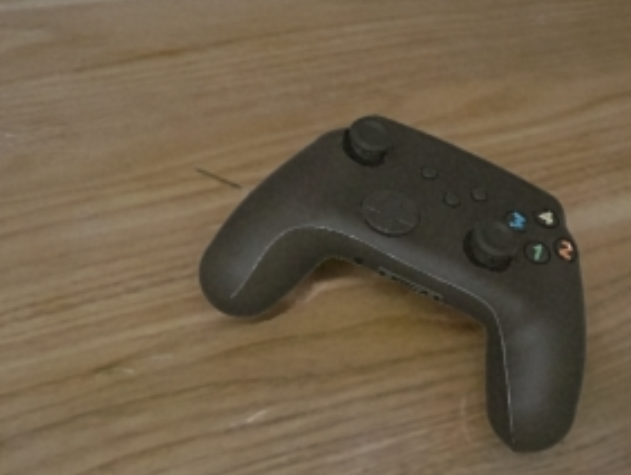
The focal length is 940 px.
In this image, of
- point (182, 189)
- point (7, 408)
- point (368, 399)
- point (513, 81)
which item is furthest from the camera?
point (513, 81)

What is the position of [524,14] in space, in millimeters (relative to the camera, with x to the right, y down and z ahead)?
(115, -122, 510)

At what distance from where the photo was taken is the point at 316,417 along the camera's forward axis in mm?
360

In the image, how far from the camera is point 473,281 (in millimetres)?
352

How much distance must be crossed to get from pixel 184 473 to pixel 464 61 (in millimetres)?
257

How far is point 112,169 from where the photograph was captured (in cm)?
40.2

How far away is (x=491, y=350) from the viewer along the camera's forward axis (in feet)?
1.19

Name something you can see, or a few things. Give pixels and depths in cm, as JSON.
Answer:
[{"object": "black game controller", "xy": [430, 245], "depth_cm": 35.5}]

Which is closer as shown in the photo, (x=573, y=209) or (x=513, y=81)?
(x=573, y=209)

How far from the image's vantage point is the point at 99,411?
34.5cm

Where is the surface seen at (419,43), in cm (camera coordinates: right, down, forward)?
(5.4, -10.0, 48.1)

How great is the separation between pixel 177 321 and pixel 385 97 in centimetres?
15.9

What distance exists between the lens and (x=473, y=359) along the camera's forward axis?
15.25 inches

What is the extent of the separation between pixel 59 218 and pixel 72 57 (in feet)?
0.28

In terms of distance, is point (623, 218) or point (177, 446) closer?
point (177, 446)

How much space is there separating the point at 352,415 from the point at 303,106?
0.15 metres

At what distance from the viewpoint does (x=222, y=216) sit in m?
0.40

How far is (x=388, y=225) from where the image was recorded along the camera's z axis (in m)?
0.36
